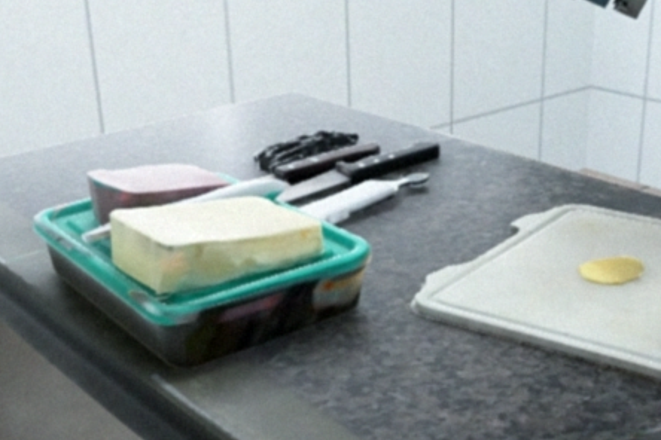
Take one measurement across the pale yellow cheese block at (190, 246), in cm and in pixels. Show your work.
Physical size ~ 15.9 cm
Edge pixels: (111, 254), (321, 233)
Size in pixels = sqrt((321 - 111)**2 + (254 - 233)**2) = 211 px
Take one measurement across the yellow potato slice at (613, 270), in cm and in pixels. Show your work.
Physical size ~ 5.3 cm
Edge pixels: (580, 275), (644, 267)
Size in pixels = sqrt((644 - 580)**2 + (275 - 267)**2) = 64 px
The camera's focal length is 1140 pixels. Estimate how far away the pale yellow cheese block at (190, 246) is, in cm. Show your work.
Distance from the camera = focal length * physical size / size in pixels = 1140 * 15.9 / 211 = 85.9 cm
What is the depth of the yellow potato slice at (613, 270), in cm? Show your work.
Distance from the camera = focal length * physical size / size in pixels = 1140 * 5.3 / 64 = 94.4 cm
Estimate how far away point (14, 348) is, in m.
1.306
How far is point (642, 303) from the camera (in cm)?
84.7
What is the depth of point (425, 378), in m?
0.782
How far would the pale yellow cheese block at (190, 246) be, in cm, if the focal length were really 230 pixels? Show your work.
Distance from the camera = focal length * physical size / size in pixels = 230 * 15.9 / 211 = 17.3 cm
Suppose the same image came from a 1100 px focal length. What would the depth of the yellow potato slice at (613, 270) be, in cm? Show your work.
Distance from the camera = focal length * physical size / size in pixels = 1100 * 5.3 / 64 = 91.1 cm
